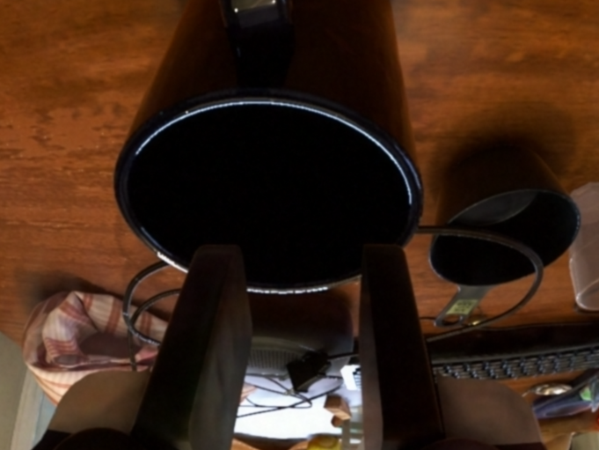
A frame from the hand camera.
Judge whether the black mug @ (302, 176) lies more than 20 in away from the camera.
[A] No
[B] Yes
A
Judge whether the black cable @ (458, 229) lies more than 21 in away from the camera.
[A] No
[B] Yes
A
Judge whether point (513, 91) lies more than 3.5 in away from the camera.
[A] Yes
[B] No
A
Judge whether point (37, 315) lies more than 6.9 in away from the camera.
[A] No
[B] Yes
B
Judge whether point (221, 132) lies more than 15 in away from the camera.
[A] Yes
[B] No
B
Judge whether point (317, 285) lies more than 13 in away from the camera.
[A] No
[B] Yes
A
